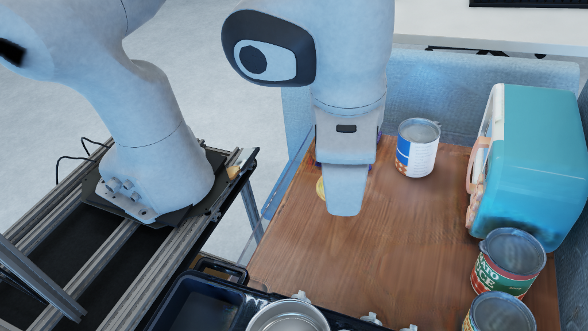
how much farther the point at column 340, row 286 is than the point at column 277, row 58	0.157 metres.
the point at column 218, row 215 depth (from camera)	0.697 metres.
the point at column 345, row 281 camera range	0.533 metres.
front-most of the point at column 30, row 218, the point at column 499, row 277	The point at column 499, row 277.
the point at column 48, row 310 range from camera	0.561 metres.
